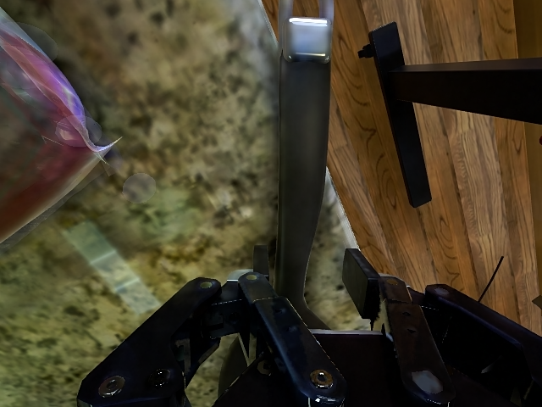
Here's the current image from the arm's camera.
Moving straight along its axis, the tool tip reaches the level of point (x=144, y=276) after 0.5 cm.
For the arm to point straight at point (x=33, y=340), its up/down shift in the gripper's own frame is 5.9 cm down.
In the pointing direction, the distance still to close between the jaws and point (x=76, y=381) is 2.1 cm.
The estimated depth of point (x=33, y=340) from the camera is 18.8 cm.
To aim directly at point (x=76, y=381), the end effector must shift, in its own camera frame, down.
To aim the arm at point (x=144, y=276), jog it 9.7 cm to the left and 1.1 cm down.
Measured against the claw, point (x=33, y=340) lies left.
